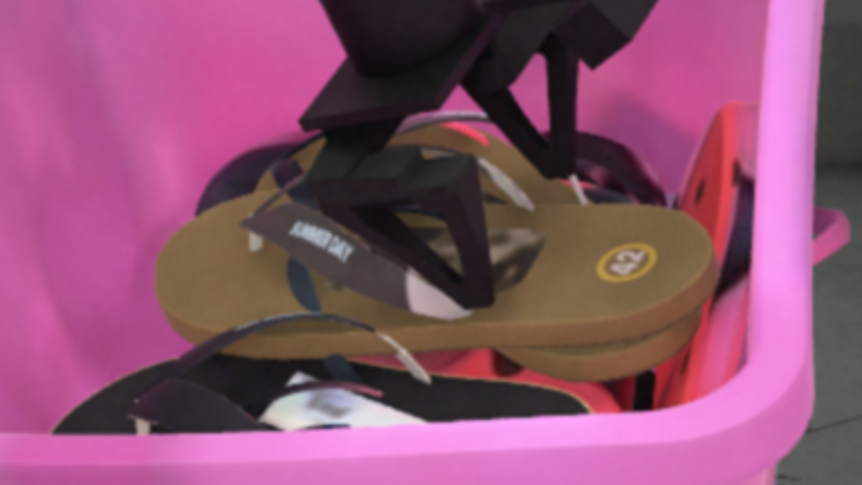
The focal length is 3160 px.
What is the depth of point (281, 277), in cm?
136.7
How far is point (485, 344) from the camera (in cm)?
129.6
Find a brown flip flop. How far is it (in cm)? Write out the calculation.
Position in the image: (647, 353)
Edge pixels: (527, 369), (693, 335)
Size in the image = sqrt((693 - 527)**2 + (369 - 335)**2) = 169 px
Actual size ~ 6.9 cm
Distance = focal length * actual size / size in the image = 3160 * 6.9 / 169 = 129.0 cm
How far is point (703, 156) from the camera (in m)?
1.423
